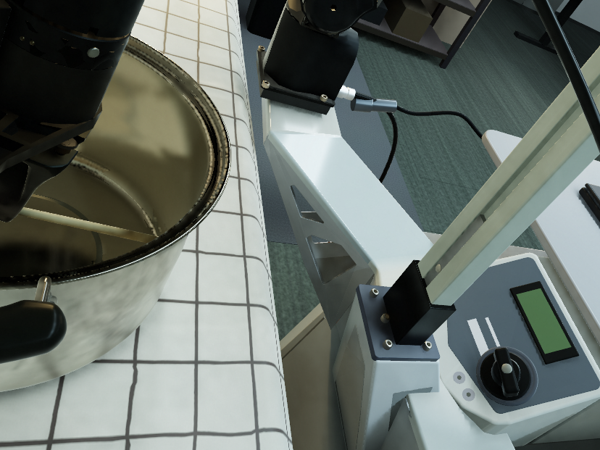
Depth estimate for the wooden chopstick located at x=37, y=215, please.
[A] 325 mm [B] 568 mm [C] 993 mm [D] 186 mm
Answer: A
Does the camera see the spot at pixel x=117, y=199 at a greater distance than the spot at pixel x=338, y=199?
[A] No [B] Yes
Answer: A
Compute the depth of the spot at pixel x=288, y=79 in camera coordinates.
[A] 1186 mm [B] 278 mm [C] 135 mm [D] 575 mm
Answer: D
The spot at pixel x=305, y=188 — depth?
[A] 200 mm [B] 341 mm [C] 581 mm [D] 117 mm
Answer: C
Distance between the spot at pixel x=596, y=264 and the wooden chopstick located at x=37, y=215 please
[A] 538 mm [B] 753 mm [C] 384 mm [D] 1054 mm
Answer: A
What distance separates the spot at pixel x=575, y=115 from the camera?
[A] 1409 mm [B] 482 mm [C] 282 mm [D] 824 mm
Answer: C
